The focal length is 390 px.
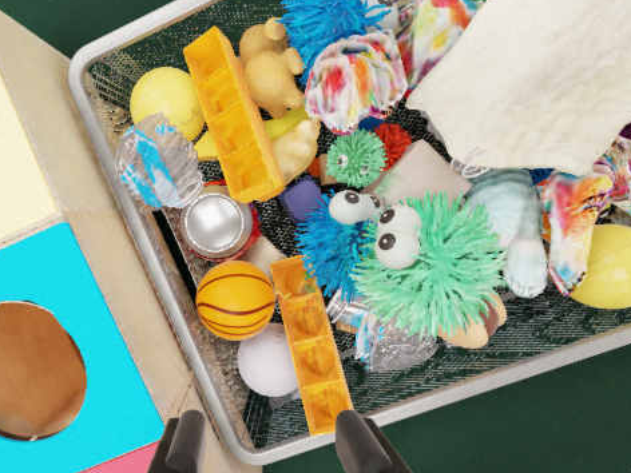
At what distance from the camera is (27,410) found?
0.244 meters

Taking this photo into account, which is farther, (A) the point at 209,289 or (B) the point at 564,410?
(B) the point at 564,410

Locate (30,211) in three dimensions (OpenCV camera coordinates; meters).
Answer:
(-0.149, -0.013, 0.179)

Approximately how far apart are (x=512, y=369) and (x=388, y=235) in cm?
13.7

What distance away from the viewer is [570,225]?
287 mm

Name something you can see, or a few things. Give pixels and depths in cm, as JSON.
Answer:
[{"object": "colourful crumpled wrapper", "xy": [372, 72], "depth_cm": 25.8}, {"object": "crushed clear plastic bottle", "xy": [154, 156], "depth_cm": 25.2}, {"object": "orange block", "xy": [242, 163], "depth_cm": 28.1}, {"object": "cream cloth", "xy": [571, 31], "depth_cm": 26.2}]

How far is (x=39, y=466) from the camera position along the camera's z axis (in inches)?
7.52

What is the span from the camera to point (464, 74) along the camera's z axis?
0.897 feet

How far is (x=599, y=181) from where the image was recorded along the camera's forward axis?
0.866 ft

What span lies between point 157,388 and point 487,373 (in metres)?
0.226

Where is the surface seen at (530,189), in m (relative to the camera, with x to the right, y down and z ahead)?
(0.140, -0.031, 0.308)

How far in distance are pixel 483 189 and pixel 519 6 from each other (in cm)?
11.6

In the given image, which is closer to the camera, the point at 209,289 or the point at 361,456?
the point at 361,456

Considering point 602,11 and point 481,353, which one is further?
point 481,353

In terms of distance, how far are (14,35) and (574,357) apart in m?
0.412

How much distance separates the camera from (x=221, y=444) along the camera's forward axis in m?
0.277

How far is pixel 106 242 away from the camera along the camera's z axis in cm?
21.8

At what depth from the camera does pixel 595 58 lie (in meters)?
0.287
